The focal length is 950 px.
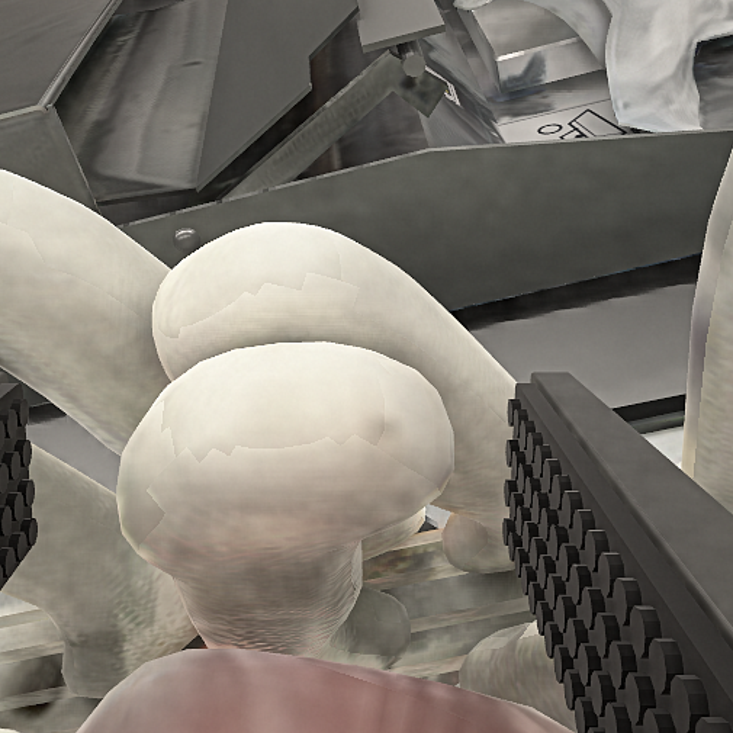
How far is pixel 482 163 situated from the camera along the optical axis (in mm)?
257

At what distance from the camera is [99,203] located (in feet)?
0.85

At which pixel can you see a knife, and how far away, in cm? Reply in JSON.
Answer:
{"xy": [260, 516], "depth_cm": 10.5}

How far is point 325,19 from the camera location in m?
0.27

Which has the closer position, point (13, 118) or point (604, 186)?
point (13, 118)

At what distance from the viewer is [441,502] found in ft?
0.56

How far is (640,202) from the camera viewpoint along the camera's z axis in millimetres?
267

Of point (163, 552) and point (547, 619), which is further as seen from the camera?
point (163, 552)

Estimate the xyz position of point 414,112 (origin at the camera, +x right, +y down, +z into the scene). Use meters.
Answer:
(0.016, -0.085, 0.316)

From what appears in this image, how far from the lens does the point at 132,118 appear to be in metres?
0.30

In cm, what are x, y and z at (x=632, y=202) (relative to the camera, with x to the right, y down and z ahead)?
(7.4, -4.6, 26.7)

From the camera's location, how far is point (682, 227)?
0.27m

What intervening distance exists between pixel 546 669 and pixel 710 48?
310 millimetres

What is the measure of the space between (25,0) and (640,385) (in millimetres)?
275

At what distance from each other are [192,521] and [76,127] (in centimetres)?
23.3

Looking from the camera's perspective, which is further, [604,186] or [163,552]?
[604,186]

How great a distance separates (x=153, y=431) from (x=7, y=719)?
14.9 centimetres

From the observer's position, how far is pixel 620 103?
1.112 feet
